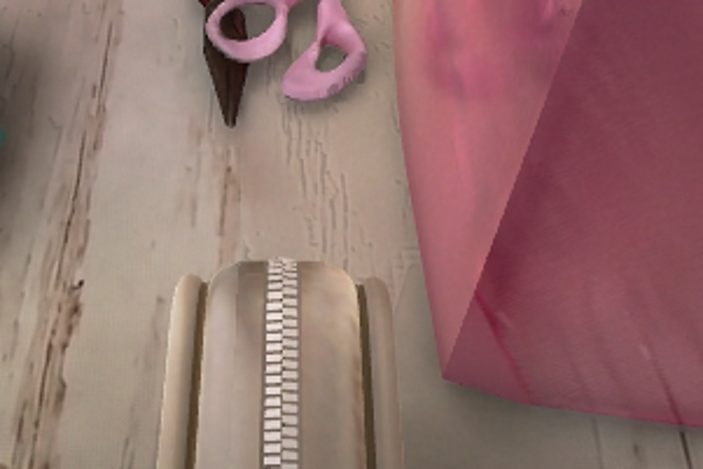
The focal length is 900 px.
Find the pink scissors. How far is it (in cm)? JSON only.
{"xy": [316, 82], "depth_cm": 33.6}
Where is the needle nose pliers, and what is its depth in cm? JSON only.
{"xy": [227, 92], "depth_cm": 33.6}
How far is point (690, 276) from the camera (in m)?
0.22
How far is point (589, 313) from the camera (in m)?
0.23
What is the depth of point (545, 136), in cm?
18.9
